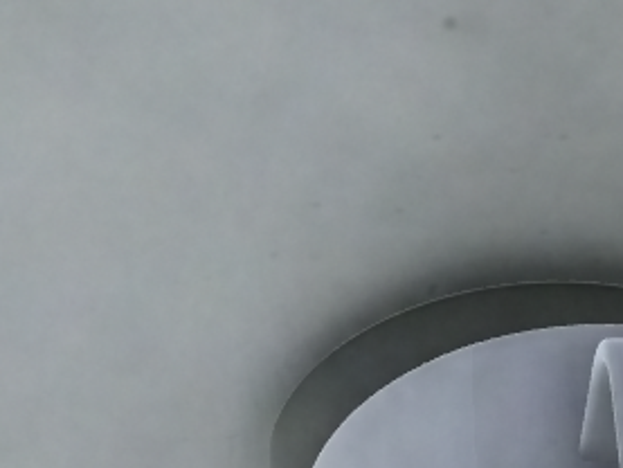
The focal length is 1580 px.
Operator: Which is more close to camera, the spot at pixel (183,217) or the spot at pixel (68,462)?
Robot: The spot at pixel (183,217)
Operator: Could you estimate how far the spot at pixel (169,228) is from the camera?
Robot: 27.5 cm
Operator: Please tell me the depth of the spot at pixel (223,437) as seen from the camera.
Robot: 31.6 cm
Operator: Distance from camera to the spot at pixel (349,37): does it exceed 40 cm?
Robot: Nope
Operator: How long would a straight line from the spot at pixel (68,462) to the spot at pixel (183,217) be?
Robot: 7.5 cm
